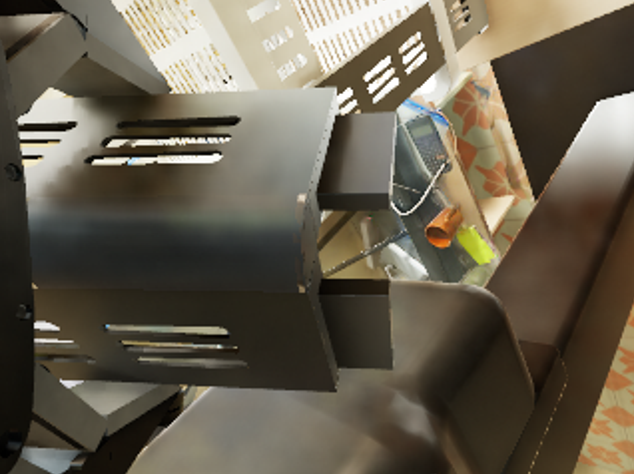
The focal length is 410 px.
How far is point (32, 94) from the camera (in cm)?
8.8
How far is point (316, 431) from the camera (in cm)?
26.5
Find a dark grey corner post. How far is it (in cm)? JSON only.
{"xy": [94, 277], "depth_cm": 9.5}
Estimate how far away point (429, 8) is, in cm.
35.9
